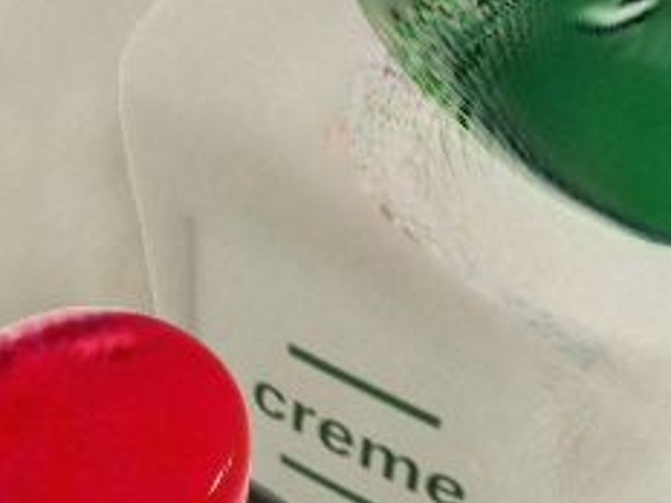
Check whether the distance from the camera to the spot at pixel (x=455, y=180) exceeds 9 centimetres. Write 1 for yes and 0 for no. 1
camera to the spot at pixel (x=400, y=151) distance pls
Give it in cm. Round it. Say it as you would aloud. Nineteen centimetres.
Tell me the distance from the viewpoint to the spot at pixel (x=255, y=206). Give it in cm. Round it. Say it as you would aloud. Twenty-one centimetres.
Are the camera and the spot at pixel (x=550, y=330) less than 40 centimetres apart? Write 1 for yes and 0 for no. 1
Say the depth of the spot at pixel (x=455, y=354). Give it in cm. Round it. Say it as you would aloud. Twenty-one centimetres.
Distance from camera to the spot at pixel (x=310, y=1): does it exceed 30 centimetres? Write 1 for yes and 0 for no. 0
